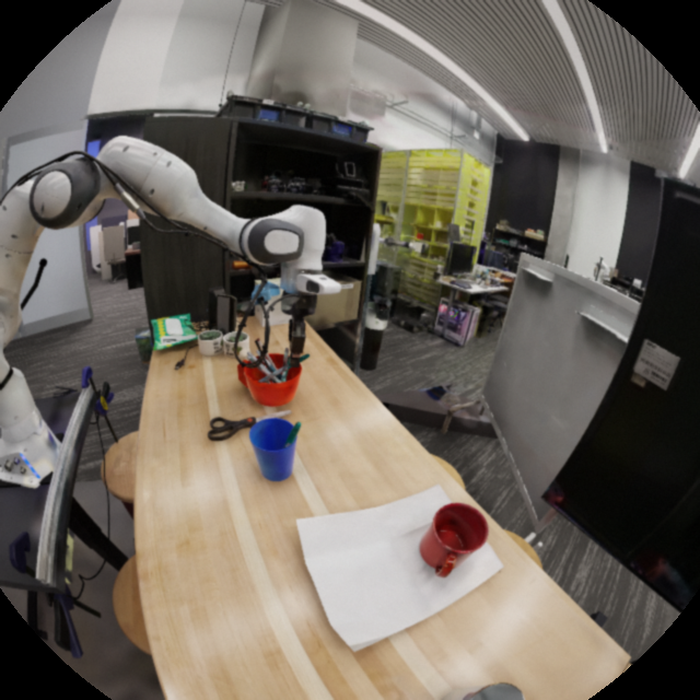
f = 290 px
Given the blue plastic cup at (267, 440) and the dark red mug at (446, 527), return the one closer to the camera. Answer in a sentence. Of the blue plastic cup at (267, 440) and the dark red mug at (446, 527), the one in front from the camera's view is the dark red mug.
What's the camera's distance to the white plant pot at (216, 345)? Answer in a sentence. The distance from the camera to the white plant pot at (216, 345) comes out to 32.3 inches.
Which one is more in the foreground, the spot at pixel (388, 434) or the black speaker at (224, 307)? Answer in a sentence. In the depth comparison of the spot at pixel (388, 434) and the black speaker at (224, 307), the closer one is the spot at pixel (388, 434).
How much distance separates the camera from the spot at pixel (395, 436)? Answer in a sentence. From the lens, the spot at pixel (395, 436) is about 24.4 inches away.
Of the spot at pixel (544, 429) and the spot at pixel (385, 650), which one is farther from the camera? Answer in a sentence. As for the spot at pixel (385, 650) and the spot at pixel (544, 429), the farther away is the spot at pixel (544, 429).
